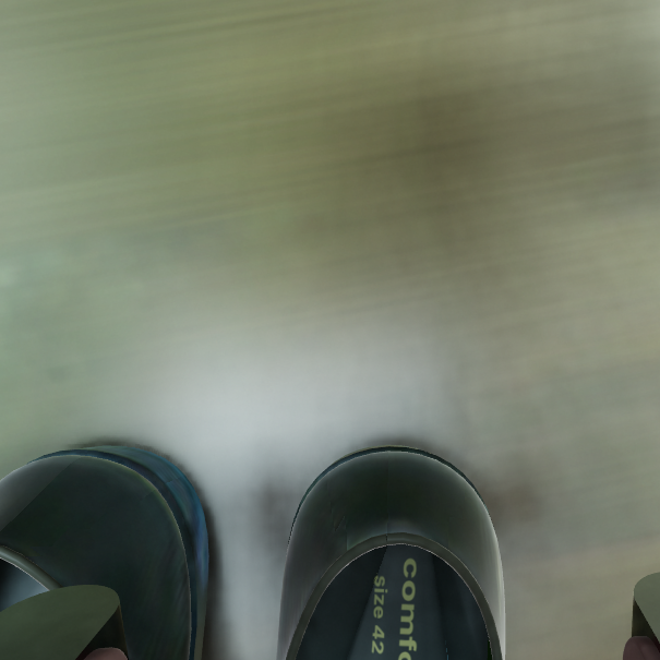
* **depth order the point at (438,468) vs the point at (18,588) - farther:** the point at (18,588)
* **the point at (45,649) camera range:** 9 cm
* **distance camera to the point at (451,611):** 19 cm
